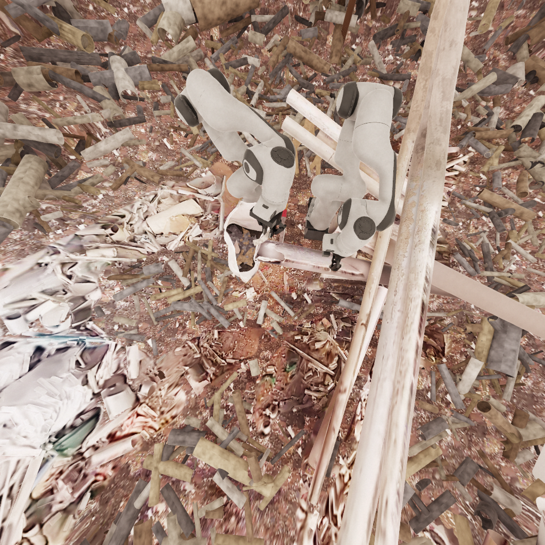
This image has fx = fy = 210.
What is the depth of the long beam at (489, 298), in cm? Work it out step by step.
Actual size ≈ 11.2 cm
Endpoints: (484, 310), (494, 290)
Size in pixels = √((494 − 484)² + (310 − 290)²) = 22 px
Distance from the camera = focal length × actual size / size in pixels = 210 × 11.2 / 22 = 106.9 cm
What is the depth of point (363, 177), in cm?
131.5
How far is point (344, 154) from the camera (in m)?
0.881
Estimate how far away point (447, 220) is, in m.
1.348
